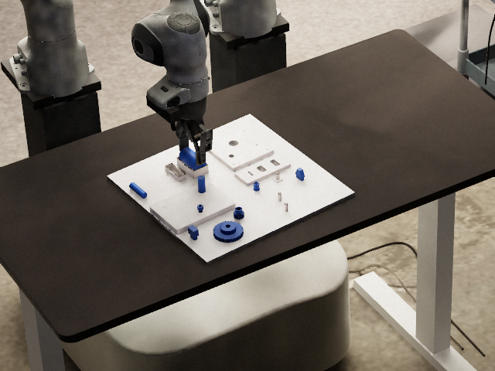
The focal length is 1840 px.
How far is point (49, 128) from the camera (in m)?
4.279
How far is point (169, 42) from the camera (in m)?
3.793
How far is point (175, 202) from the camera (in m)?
3.898
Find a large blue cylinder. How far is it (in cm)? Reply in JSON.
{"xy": [188, 157], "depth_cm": 399.0}
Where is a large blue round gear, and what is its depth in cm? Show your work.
Position in the image: (228, 227)
Edges: (213, 231), (243, 231)
Size in the image = 243 - 213 = 30 px
True size ≈ 6.2 cm
Depth = focal length × true size / size in the image = 1840 × 6.2 / 30 = 380.3 cm
